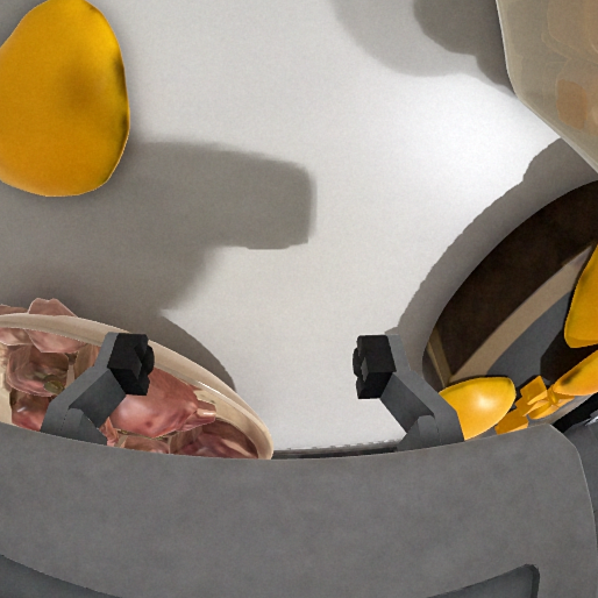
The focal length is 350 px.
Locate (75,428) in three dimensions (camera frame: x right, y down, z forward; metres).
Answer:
(-0.065, 0.039, 0.083)

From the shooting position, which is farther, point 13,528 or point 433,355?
point 433,355

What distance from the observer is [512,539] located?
2.38 inches

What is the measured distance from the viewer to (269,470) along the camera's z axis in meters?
0.075

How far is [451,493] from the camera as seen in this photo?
0.071m

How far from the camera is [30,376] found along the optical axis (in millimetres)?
171

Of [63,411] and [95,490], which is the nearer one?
[95,490]

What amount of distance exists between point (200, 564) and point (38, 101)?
0.145m

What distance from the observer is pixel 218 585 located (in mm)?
55

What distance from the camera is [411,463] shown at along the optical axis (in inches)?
3.04

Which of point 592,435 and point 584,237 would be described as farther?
point 592,435

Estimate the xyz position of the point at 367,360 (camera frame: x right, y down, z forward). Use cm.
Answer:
(2.2, 2.0, 11.0)

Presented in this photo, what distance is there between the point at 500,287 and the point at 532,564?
0.422ft

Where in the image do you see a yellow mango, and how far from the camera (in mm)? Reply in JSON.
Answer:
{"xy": [72, 149], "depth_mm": 100}

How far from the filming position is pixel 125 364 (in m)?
0.103

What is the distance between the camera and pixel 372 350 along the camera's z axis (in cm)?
11.3

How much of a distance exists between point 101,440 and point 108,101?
11.7cm

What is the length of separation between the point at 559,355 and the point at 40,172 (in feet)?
0.968
